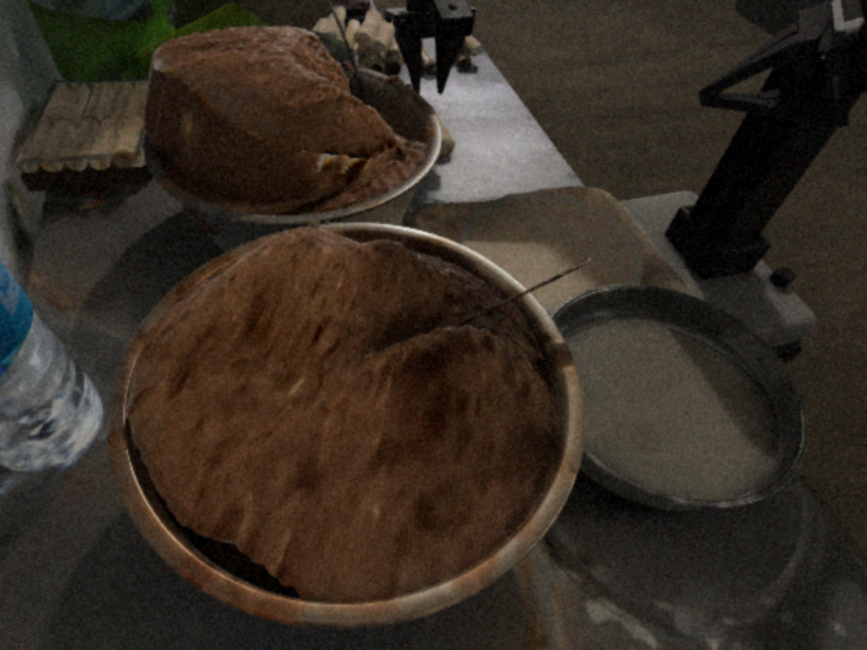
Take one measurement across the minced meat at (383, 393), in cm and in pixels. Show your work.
True span: about 26.8 cm
Endpoints: (174, 526), (517, 309)
Span in pixels = sqrt((517 - 174)^2 + (526 - 309)^2) = 406 px
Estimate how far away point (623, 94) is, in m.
2.113
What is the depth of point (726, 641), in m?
0.373
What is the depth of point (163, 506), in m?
0.326
